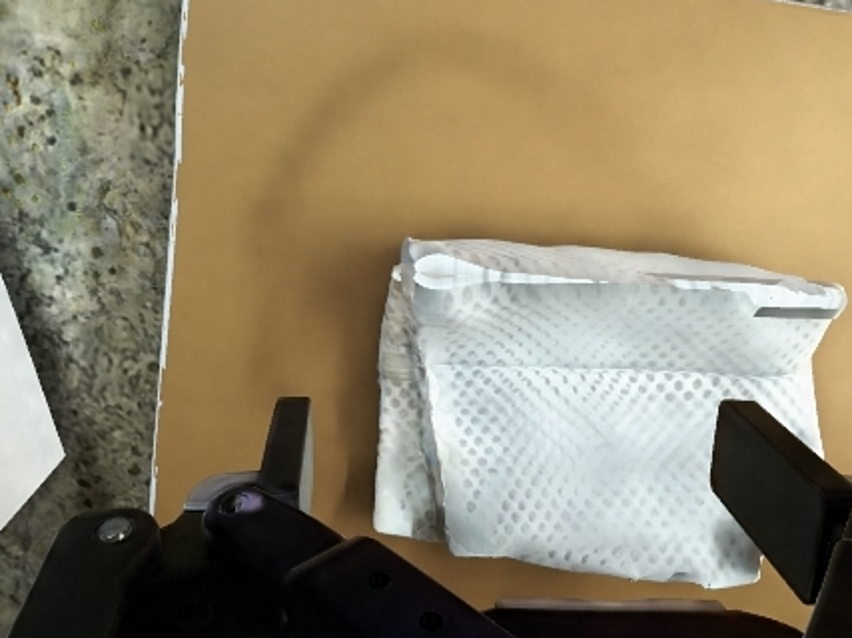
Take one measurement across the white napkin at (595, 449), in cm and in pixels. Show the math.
Actual size: about 14.1 cm
Opposite edges: (579, 572), (622, 251)
Size in pixels = sqrt((622 - 579)^2 + (572 - 251)^2) = 324 px
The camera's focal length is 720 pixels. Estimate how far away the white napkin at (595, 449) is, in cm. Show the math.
Depth = focal length * actual size / size in pixels = 720 * 14.1 / 324 = 31.3 cm
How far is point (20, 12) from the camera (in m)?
0.337
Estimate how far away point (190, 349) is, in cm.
33.8
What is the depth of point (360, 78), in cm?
30.3
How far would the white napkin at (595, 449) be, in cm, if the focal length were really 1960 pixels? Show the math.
Depth = focal length * actual size / size in pixels = 1960 * 14.1 / 324 = 85.3 cm
